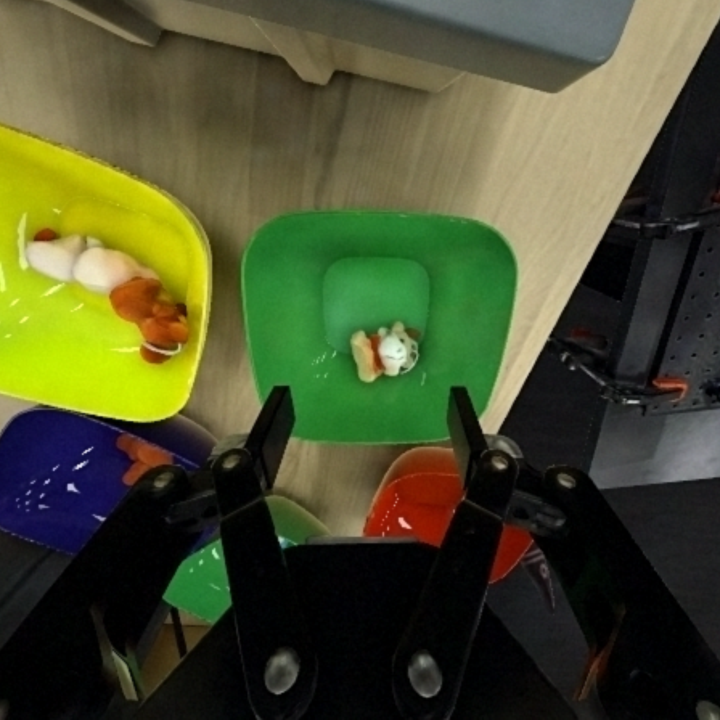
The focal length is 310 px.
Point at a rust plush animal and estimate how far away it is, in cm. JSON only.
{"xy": [166, 322], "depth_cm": 25.7}
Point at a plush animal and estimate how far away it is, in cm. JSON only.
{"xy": [389, 343], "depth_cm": 29.5}
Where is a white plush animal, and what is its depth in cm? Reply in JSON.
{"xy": [113, 272], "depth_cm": 25.0}
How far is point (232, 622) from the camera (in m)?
0.067
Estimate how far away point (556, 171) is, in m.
0.269
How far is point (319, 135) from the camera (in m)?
0.249
